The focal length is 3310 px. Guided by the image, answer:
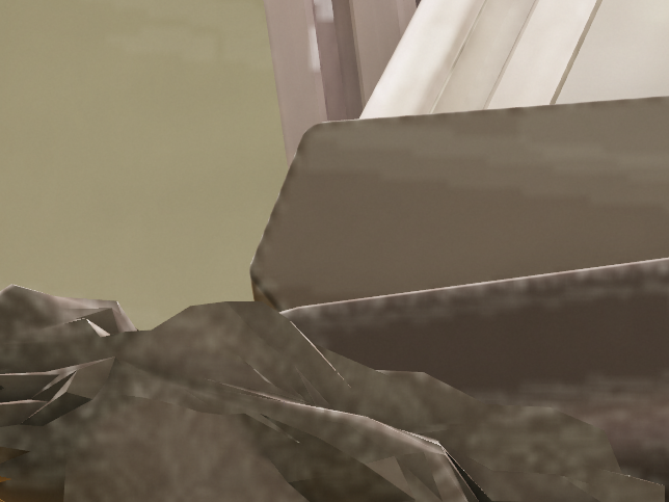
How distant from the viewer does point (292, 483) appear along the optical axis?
409mm

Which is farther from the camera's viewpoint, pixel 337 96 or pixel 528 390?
pixel 337 96

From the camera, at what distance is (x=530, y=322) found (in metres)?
0.648

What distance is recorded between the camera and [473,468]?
1.361ft

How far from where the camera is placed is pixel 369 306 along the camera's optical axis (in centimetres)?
65.8

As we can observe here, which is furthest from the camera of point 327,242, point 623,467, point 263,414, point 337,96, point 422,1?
point 337,96

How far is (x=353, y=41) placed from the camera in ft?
2.990

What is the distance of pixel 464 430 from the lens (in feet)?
1.384

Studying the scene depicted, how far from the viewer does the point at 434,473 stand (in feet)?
1.333

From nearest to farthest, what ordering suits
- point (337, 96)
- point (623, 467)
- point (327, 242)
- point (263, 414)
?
point (263, 414), point (623, 467), point (327, 242), point (337, 96)

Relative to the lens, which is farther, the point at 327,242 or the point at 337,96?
the point at 337,96

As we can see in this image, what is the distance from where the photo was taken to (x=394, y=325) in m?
0.651

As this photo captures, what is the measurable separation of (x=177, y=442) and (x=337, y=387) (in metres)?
0.028

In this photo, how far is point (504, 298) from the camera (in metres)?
0.654

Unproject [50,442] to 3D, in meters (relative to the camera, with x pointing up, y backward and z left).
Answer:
(-0.024, -0.412, 0.035)

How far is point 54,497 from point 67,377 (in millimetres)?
17

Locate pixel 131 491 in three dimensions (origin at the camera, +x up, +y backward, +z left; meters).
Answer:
(-0.030, -0.408, 0.025)

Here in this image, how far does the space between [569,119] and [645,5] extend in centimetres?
6.5

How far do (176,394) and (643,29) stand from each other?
40.7 centimetres

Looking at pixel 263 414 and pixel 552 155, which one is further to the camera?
pixel 552 155

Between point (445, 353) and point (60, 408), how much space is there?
235 millimetres

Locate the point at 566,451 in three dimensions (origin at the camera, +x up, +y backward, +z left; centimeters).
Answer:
(-2.5, -41.9, -2.9)
